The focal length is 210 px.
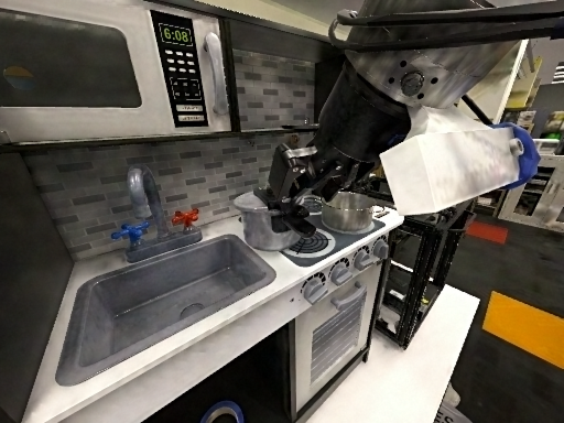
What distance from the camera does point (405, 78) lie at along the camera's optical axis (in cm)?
11.4

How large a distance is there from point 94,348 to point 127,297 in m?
0.110

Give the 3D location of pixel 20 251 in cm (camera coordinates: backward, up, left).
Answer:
(-23.7, -4.6, 29.9)

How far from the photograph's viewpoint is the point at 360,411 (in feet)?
1.888

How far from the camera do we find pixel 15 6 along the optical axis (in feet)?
0.644

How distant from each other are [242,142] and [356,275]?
408 mm

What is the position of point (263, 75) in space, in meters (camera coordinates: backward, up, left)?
(-0.478, 0.314, 0.042)

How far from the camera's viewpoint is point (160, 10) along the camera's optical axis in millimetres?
255

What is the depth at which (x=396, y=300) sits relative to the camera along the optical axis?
2.770 ft

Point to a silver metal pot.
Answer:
[350, 206]

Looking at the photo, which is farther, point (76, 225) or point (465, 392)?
point (465, 392)

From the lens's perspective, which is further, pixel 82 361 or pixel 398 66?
pixel 82 361

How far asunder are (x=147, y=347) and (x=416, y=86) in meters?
0.326

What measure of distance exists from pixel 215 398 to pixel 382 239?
59.8cm

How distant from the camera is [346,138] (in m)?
0.165

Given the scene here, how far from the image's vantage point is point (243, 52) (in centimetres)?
43.8

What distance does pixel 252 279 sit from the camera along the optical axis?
1.230ft

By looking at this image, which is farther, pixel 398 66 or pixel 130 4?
pixel 130 4
